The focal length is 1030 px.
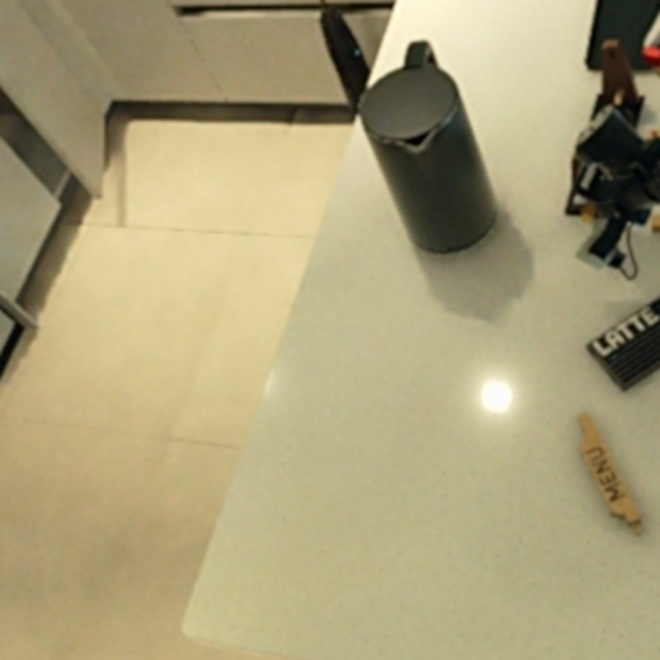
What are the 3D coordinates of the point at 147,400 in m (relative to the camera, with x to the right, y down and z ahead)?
(-0.427, 0.167, 2.506)

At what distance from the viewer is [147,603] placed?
2.227 meters

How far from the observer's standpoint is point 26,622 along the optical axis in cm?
230.1

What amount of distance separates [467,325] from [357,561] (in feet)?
1.115

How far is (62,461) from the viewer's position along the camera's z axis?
8.183 feet

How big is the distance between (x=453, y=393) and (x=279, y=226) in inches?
56.13

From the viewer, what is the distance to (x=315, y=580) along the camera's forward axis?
1.235 metres

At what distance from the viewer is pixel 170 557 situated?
226.6cm

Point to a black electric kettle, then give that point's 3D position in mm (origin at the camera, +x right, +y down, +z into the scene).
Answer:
[429,105], at (122, -271, 1240)

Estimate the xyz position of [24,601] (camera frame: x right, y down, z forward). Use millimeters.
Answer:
(-660, 595, 2331)

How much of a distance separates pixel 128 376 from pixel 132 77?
0.837 m

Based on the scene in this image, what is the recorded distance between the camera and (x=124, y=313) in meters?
2.673

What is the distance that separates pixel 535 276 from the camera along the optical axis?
135.1 centimetres

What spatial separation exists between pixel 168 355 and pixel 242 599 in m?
1.357

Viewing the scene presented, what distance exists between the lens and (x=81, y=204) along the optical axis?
9.606 ft
